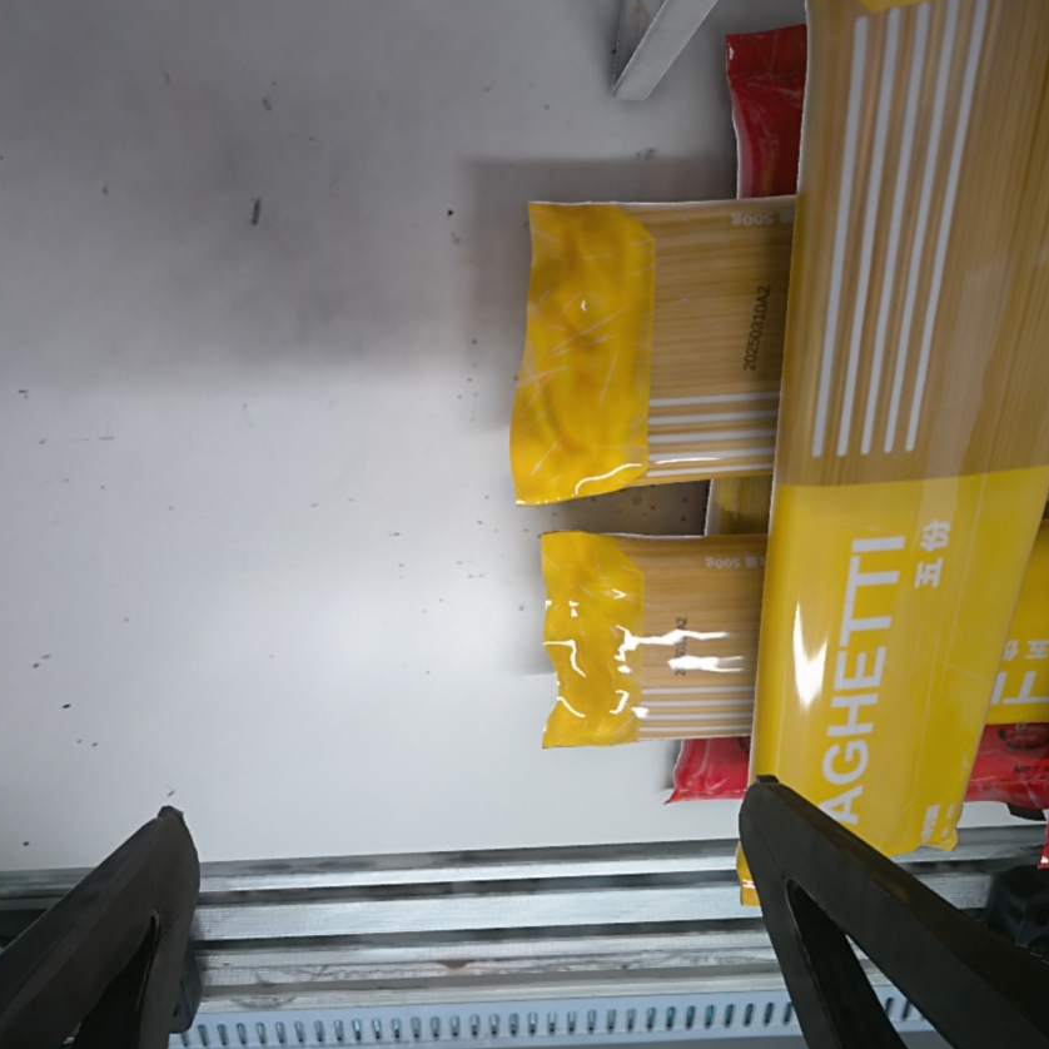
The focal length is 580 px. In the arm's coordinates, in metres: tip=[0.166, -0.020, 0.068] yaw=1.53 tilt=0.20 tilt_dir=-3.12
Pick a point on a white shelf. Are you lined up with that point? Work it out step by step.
White shelf: pixel (641, 64)
Going straight down, the gripper lands at: (454, 555)
Error right in the picture ≈ 0.062 m
Error up in the picture ≈ 0.155 m
Picture right, in the arm's axes = (cos(yaw), sin(yaw)) = (cos(1.53), sin(1.53)) = (0.041, 0.999)
Picture up, in the arm's axes = (-sin(yaw), cos(yaw)) = (-0.999, 0.041)
Move = error right × picture right + error up × picture up = 0.062 × (0.041, 0.999) + 0.155 × (-0.999, 0.041) = (-0.152, 0.068) m
Goal = tip + move = (0.166, -0.020) + (-0.152, 0.068) = (0.014, 0.048) m
Distance to move = √((-0.152)² + 0.068²) = 0.167 m
Lined up (within 0.02 m)? 0.167 ≥ 0.02, so no
